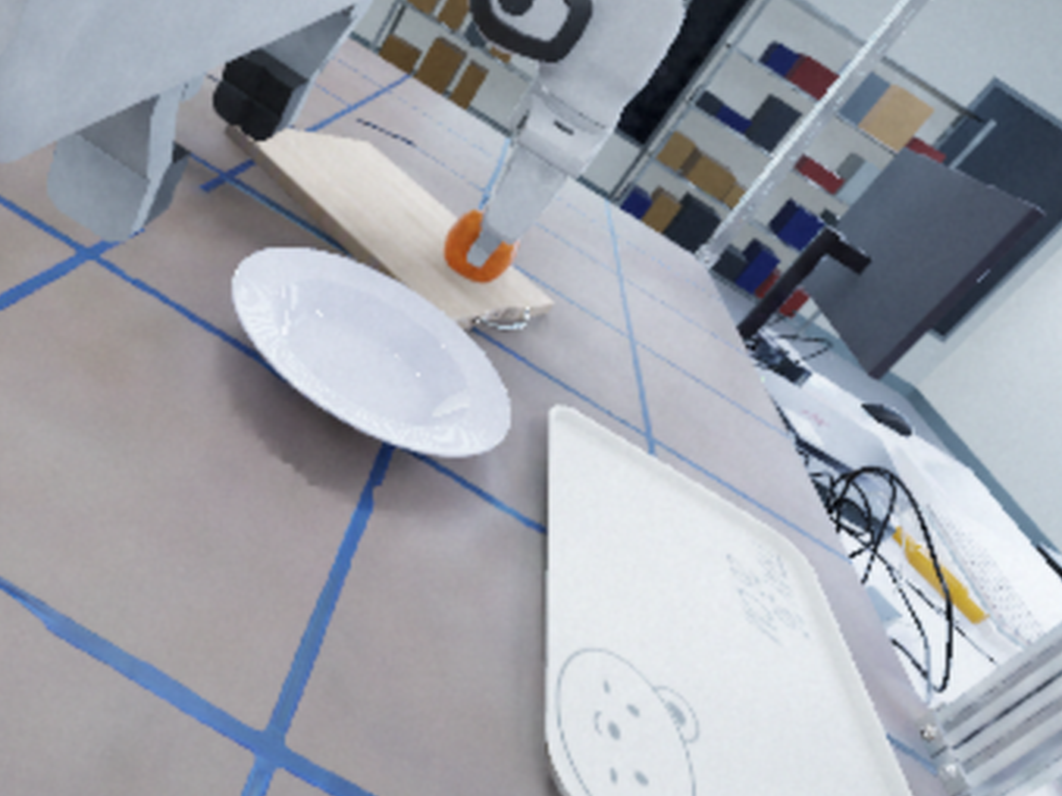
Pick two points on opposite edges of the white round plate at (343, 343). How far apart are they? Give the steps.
Actual size ≈ 21.4 cm
Edge pixels: (241, 265), (500, 438)
Apparent size = sqrt((500 - 241)^2 + (438 - 265)^2) = 311 px
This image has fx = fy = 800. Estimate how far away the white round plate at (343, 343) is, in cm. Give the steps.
Depth = focal length * actual size / apparent size = 800 * 21.4 / 311 = 55.0 cm
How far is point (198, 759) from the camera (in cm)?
30.6
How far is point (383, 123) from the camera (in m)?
1.212
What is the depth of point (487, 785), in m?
0.364
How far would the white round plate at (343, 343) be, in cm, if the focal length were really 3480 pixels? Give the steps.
Depth = focal length * actual size / apparent size = 3480 * 21.4 / 311 = 239.5 cm
